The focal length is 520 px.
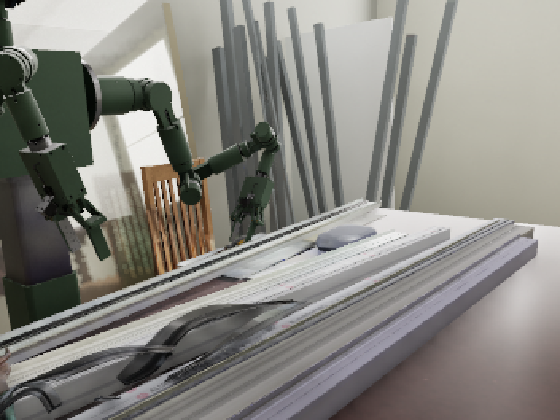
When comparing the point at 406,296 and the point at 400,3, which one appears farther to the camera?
the point at 400,3

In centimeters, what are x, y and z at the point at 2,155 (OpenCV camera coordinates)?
(-63.3, -12.4, 117.0)

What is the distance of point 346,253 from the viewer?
1430mm

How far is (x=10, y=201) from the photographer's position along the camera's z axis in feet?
4.062

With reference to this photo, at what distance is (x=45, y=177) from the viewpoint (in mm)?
866

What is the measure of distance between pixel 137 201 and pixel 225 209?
90.8 centimetres

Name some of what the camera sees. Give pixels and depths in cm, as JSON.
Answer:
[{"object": "wooden chair", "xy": [163, 175], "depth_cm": 245.2}, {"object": "long white aluminum profile", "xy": [96, 318], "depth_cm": 108.9}]

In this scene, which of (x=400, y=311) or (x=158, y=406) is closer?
(x=158, y=406)

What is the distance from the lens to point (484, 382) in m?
0.859

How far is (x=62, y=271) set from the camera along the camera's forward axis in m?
1.340

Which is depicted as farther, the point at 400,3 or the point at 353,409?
the point at 400,3

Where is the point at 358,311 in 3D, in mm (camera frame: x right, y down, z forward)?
(156, 202, 1041)

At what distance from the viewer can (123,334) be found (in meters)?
0.955

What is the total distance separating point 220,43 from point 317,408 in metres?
2.852

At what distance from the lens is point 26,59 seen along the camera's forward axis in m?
0.839

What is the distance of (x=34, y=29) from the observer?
223.0cm

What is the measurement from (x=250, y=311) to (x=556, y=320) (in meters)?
0.627

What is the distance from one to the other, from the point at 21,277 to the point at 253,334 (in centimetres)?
70.0
